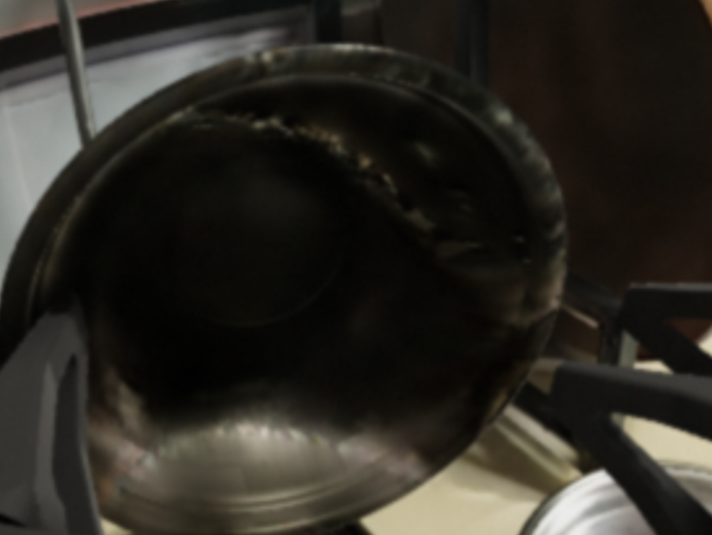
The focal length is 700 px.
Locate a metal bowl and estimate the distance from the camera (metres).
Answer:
[336, 312], 0.241 metres

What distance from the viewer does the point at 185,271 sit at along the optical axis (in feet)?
0.688

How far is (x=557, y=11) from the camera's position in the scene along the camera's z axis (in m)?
0.312

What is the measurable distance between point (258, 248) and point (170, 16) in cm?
26.1

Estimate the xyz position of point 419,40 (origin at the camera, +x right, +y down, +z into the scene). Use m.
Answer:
(0.039, -0.153, 0.452)

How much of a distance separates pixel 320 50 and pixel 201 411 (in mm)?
135

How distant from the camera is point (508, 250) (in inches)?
7.96

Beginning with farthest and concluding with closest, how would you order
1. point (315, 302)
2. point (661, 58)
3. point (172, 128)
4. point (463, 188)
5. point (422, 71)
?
point (661, 58) → point (315, 302) → point (463, 188) → point (172, 128) → point (422, 71)

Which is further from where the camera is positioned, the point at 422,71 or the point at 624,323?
the point at 624,323

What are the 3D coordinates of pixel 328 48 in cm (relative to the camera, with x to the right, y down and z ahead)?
(-0.7, -4.3, 13.4)

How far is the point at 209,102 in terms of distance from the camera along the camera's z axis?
0.177 m

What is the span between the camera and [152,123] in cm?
13.0

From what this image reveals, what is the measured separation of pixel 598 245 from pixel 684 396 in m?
0.245

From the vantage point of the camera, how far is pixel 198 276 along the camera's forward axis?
0.212 m

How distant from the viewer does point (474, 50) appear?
0.338 m

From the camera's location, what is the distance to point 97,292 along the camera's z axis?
0.642ft

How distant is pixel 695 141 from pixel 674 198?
0.037m

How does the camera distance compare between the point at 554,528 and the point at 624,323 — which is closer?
the point at 624,323
